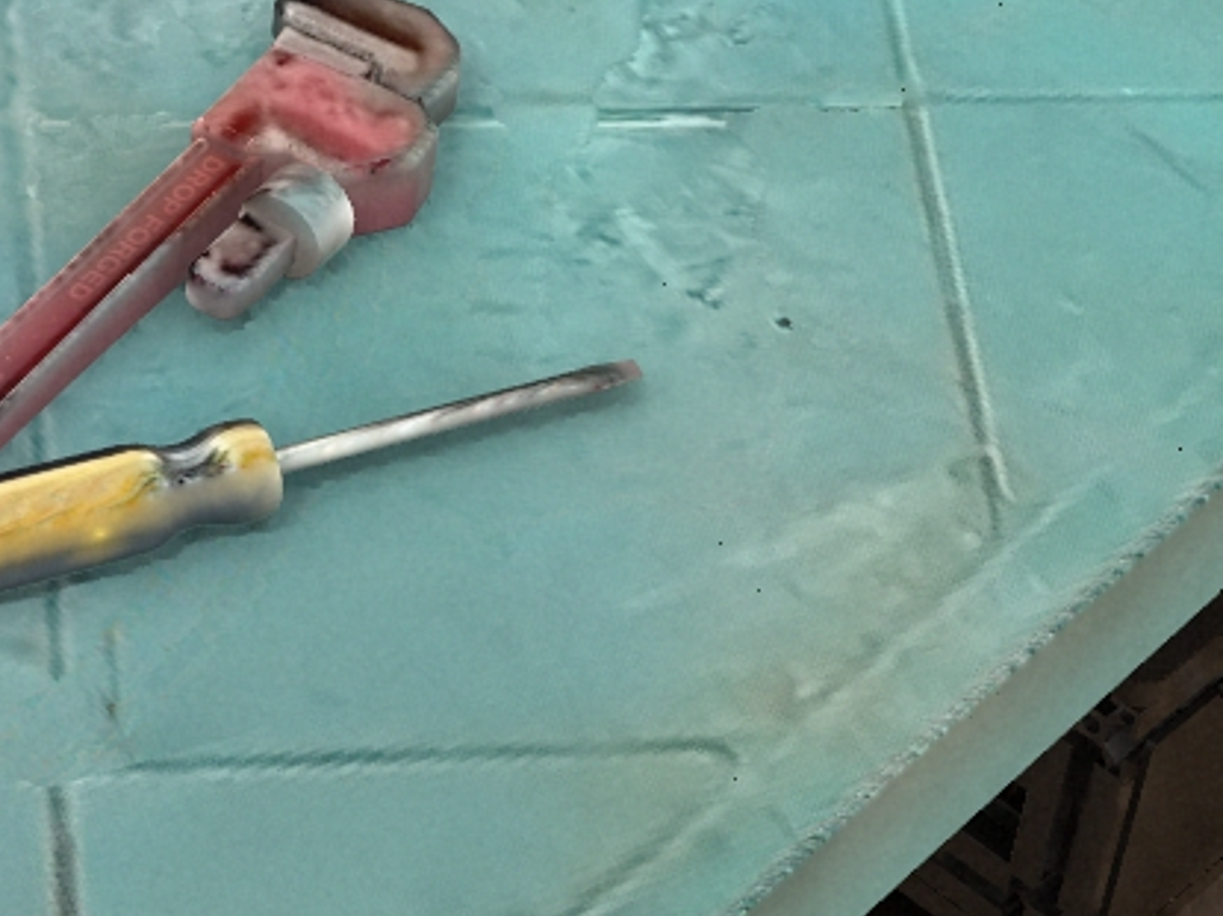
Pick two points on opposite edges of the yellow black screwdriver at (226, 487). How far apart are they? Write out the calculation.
Physical span ≈ 1.9 cm
Opposite edges: (211, 427), (236, 527)
Span in pixels = √((236 − 211)² + (527 − 427)²) = 103 px
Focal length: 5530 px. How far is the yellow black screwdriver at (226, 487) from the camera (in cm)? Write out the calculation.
Distance = focal length × physical span ÷ span in pixels = 5530 × 1.9 ÷ 103 = 102.0 cm
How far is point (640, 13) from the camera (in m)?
1.16
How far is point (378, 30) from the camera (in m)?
1.12
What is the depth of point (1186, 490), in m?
1.07
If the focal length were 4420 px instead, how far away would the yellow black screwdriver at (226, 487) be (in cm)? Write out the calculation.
Distance = focal length × physical span ÷ span in pixels = 4420 × 1.9 ÷ 103 = 81.5 cm
